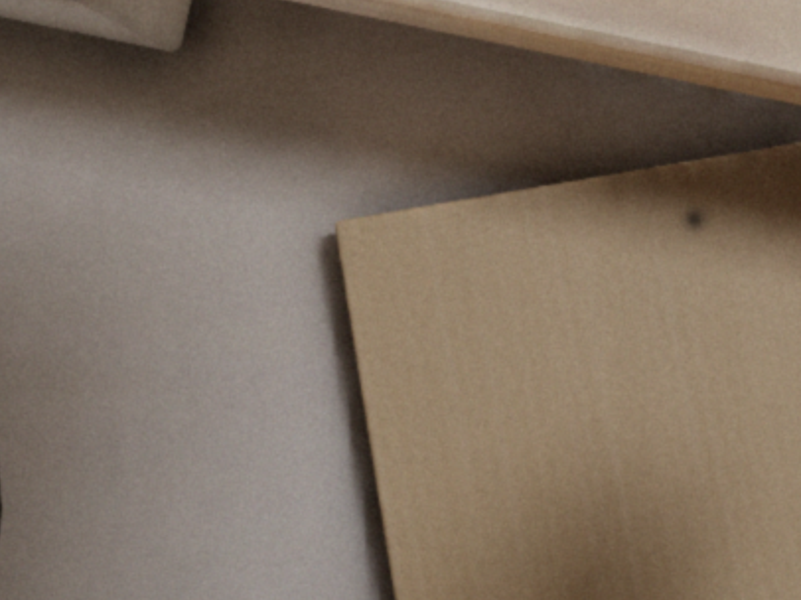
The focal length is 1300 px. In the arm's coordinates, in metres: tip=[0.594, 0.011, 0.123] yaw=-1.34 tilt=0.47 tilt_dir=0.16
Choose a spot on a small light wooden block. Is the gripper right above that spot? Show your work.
Small light wooden block: at (638, 419)
Where the gripper would land: (552, 335)
Gap right in the picture ≈ 0.012 m
Gap up in the picture ≈ -0.012 m
Picture right, in the arm's axes = (cos(yaw), sin(yaw)) = (cos(-1.34), sin(-1.34)) = (0.229, -0.973)
Picture up, in the arm's axes = (-sin(yaw), cos(yaw)) = (0.973, 0.229)
Move = gap right × picture right + gap up × picture up = 0.012 × (0.229, -0.973) + (-0.012) × (0.973, 0.229) = (-0.009, -0.014) m
Goal = tip + move = (0.594, 0.011) + (-0.009, -0.014) = (0.585, -0.003) m
Distance to move = √((-0.009)² + (-0.014)²) = 0.017 m
Lined up (within 0.02 m)? 0.017 < 0.02, so yes
